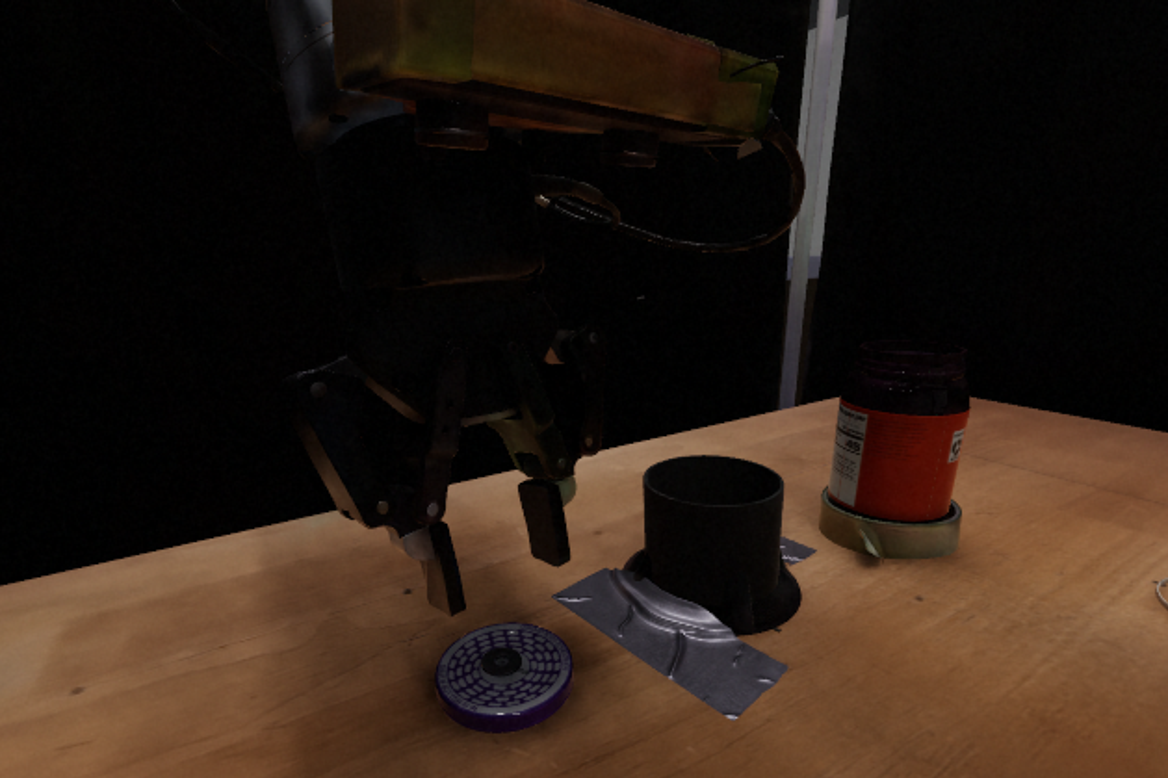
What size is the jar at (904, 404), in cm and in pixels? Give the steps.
Actual span: about 12.3 cm
Endpoints: (888, 521), (913, 341)
Span in pixels = sqrt((913 - 888)^2 + (521 - 341)^2) = 182 px
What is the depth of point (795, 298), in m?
0.93
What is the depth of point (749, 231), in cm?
92.2
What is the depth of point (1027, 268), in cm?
70.2
